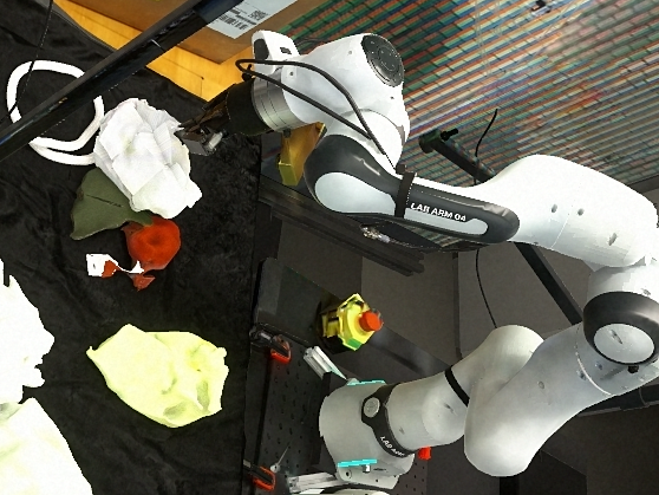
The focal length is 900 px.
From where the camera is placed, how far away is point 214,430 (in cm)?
136.4

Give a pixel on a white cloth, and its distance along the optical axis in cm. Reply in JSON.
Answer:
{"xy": [158, 164], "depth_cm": 124.8}

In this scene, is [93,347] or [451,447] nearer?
[93,347]

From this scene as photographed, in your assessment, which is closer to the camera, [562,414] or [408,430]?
[562,414]

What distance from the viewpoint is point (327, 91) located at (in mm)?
1076

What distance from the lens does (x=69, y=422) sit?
1.176 meters

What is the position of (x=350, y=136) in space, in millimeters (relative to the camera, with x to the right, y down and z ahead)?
(25, -132, 1072)

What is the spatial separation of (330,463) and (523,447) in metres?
0.379

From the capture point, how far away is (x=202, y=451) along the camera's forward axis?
1336 mm

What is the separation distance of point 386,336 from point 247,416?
455 mm

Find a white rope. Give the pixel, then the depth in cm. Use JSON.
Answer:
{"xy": [39, 142], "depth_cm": 122.7}

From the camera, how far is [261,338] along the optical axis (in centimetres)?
154.0

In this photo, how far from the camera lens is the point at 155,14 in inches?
56.65

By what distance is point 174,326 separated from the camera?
1.356m

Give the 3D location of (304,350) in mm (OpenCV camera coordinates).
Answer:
(-47, 189, 1663)

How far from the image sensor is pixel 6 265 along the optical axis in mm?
1168

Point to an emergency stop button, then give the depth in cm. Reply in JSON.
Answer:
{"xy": [347, 318], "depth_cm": 168.5}

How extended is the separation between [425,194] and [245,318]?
20.57 inches

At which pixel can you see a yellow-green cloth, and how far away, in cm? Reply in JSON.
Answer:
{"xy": [160, 378], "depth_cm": 126.2}

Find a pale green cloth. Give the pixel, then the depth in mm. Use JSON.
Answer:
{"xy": [4, 461], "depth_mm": 1039}

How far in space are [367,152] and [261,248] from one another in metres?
1.824

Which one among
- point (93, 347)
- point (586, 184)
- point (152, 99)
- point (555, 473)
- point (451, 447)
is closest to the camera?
point (586, 184)
